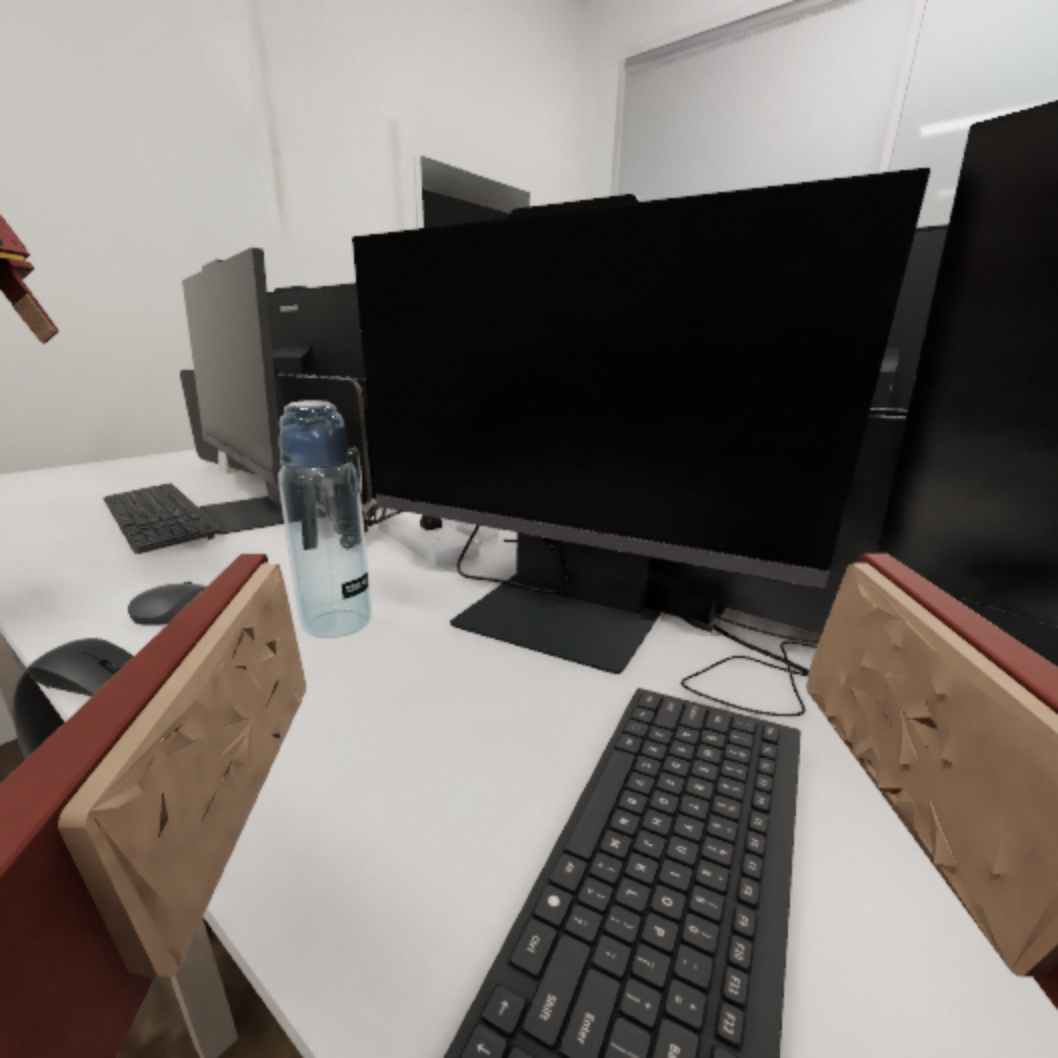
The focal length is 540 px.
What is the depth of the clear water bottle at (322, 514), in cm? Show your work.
Physical size ≈ 26.2 cm
Edges: (313, 400), (332, 637)
Apparent size = √((332 − 313)² + (637 − 400)²) = 238 px
Depth = focal length × physical size ÷ apparent size = 540 × 26.2 ÷ 238 = 59.4 cm
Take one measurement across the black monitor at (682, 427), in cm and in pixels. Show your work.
Physical size ≈ 54.6 cm
Edges: (372, 457), (869, 410)
Apparent size = √((869 − 372)² + (457 − 410)²) = 499 px
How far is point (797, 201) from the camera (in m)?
0.42
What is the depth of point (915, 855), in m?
0.37
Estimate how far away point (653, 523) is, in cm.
56.7
